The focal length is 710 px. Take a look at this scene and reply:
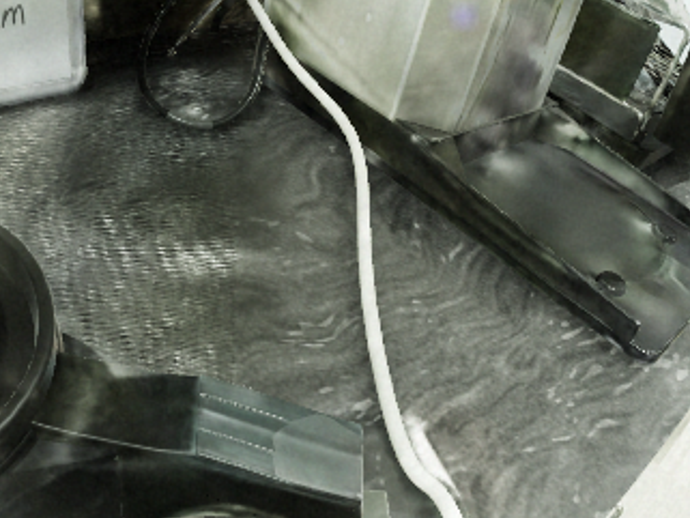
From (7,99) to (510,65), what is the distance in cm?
40.3

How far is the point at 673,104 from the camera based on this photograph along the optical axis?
63.5cm

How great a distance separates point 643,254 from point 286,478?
479 millimetres

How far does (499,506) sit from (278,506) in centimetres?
23.2

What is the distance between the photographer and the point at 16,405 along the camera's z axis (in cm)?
11.8

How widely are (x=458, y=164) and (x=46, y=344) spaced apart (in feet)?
1.389

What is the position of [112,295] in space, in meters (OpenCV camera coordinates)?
(-0.132, 0.022, 0.388)

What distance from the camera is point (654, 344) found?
17.78 inches

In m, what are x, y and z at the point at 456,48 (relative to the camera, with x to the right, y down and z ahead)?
(0.083, -0.154, 0.500)

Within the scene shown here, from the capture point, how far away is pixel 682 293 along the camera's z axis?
1.673 ft

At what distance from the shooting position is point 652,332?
1.517 feet

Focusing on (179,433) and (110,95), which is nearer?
(179,433)

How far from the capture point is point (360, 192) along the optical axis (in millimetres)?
483

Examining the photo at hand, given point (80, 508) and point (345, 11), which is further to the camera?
point (345, 11)

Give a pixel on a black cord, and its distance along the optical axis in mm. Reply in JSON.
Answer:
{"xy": [261, 63], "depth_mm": 572}

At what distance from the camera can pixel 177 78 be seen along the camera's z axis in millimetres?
607

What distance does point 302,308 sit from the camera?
421 mm

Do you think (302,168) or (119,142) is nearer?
(119,142)
